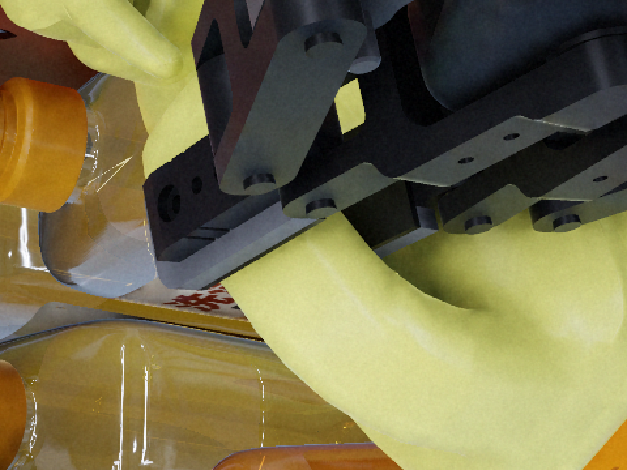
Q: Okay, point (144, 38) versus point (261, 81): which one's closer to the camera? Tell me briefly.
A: Point (261, 81) is closer.
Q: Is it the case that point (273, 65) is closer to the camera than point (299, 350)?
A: yep
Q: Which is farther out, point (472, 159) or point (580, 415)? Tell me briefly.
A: Point (580, 415) is deeper.
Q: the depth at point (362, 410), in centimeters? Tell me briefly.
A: Its depth is about 34.1 cm.
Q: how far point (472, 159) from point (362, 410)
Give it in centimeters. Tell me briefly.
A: My estimate is 5.9 cm.
